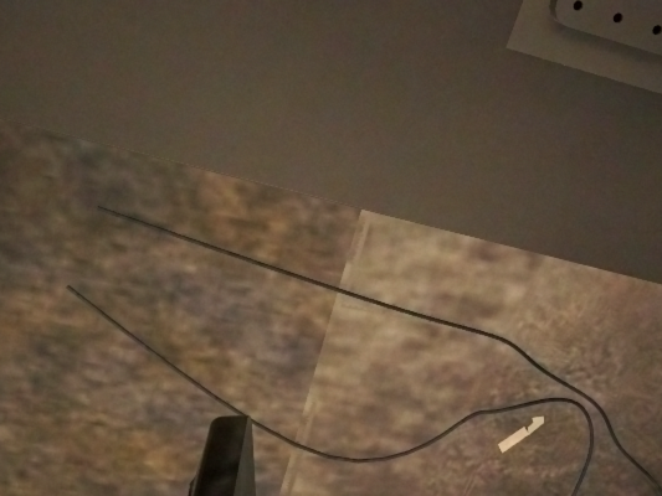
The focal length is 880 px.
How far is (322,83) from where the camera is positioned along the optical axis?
20.50 inches

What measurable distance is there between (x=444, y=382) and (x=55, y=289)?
2.196 ft

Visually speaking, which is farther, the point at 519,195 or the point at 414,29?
the point at 519,195

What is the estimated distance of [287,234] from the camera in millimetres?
1387

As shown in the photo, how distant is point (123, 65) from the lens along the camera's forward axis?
0.506 metres

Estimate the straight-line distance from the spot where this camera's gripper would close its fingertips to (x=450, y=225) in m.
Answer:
0.399

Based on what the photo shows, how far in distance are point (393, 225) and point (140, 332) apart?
0.448 m

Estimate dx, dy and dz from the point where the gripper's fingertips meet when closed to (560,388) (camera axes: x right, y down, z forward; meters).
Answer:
(0.375, 0.213, 1.376)

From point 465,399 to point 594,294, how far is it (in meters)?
0.286

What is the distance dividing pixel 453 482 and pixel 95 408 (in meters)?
0.658

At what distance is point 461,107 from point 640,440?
1256mm

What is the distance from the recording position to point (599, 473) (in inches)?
64.13

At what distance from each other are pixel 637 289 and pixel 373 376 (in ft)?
1.537

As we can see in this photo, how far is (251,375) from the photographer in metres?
1.483

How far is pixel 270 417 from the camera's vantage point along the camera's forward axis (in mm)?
1520

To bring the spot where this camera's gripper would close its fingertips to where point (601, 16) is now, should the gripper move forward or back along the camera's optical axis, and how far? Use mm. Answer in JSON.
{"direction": "forward", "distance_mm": 336}

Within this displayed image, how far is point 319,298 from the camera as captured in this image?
1.437 m

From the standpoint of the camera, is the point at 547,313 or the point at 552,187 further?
the point at 547,313

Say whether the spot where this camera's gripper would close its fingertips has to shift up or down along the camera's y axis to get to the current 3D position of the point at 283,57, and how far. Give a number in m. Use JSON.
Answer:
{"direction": "up", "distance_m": 0.146}

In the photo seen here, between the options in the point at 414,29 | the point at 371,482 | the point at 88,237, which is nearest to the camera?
the point at 414,29

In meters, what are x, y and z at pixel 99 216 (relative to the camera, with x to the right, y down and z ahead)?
(-0.357, -0.049, 1.348)

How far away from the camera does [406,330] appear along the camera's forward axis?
1.474 metres

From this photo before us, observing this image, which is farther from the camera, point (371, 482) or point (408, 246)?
point (371, 482)

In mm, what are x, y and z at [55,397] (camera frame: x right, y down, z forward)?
(-464, 252, 1468)

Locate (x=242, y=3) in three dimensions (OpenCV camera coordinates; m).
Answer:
(-0.050, -0.140, 0.499)

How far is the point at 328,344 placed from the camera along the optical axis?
147.2 centimetres

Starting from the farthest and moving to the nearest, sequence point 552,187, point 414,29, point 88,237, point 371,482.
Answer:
1. point 371,482
2. point 88,237
3. point 552,187
4. point 414,29
